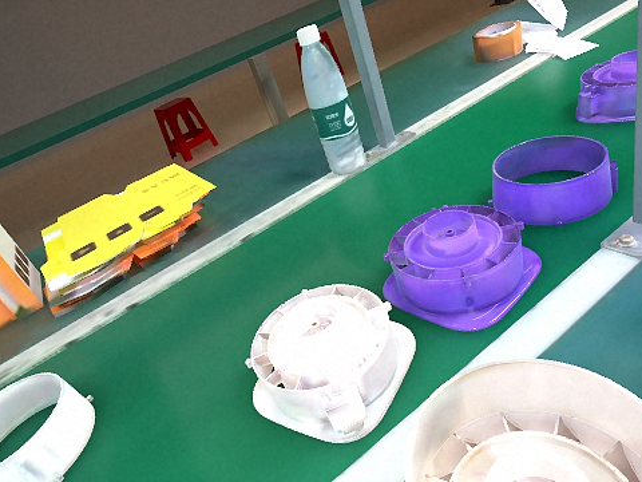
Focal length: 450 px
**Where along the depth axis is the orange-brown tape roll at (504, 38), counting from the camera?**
38.5 inches

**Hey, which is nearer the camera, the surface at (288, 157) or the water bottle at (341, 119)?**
the water bottle at (341, 119)

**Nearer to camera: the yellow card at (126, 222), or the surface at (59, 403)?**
the surface at (59, 403)

